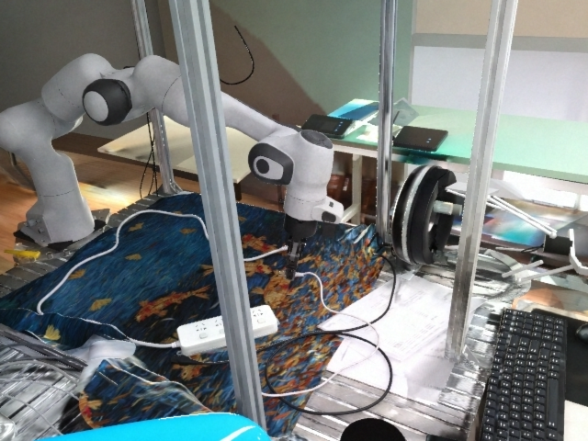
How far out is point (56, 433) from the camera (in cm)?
84.7

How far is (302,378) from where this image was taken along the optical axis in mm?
1022

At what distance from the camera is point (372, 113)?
2561 mm

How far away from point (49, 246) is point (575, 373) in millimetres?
1330

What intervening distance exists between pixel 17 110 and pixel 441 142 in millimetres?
1514

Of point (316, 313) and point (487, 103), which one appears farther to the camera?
point (316, 313)

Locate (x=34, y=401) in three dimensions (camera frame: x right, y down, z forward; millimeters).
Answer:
(-447, 311, 912)

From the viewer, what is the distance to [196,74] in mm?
569

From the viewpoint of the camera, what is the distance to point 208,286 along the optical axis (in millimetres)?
1319

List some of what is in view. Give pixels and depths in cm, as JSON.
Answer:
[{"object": "black flat slab", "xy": [432, 143], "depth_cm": 209.4}, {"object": "black power cable", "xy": [272, 390], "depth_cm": 99.3}, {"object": "keyboard", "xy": [531, 394], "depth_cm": 94.9}]

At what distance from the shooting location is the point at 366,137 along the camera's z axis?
2266 millimetres

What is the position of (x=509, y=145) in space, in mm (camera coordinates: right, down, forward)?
(851, -296, 2093)

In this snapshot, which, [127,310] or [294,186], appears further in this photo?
[127,310]

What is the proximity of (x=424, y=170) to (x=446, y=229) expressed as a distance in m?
0.199

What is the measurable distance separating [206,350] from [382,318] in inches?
15.21

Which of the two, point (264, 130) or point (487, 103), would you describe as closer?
point (487, 103)

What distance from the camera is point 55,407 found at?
0.896 metres

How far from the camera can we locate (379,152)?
4.448ft
